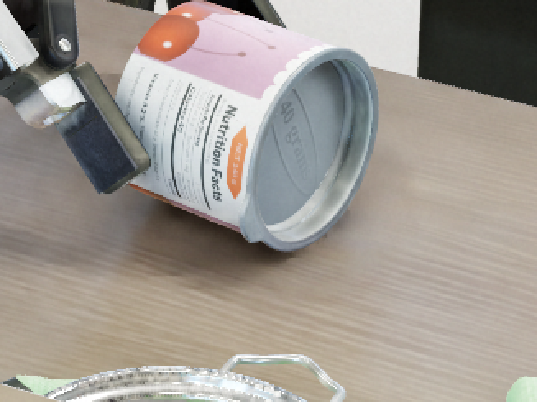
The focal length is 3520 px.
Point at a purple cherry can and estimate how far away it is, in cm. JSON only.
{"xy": [191, 138], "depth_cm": 107.0}
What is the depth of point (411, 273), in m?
1.08
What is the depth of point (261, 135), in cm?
105.5
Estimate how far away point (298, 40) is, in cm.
108.0
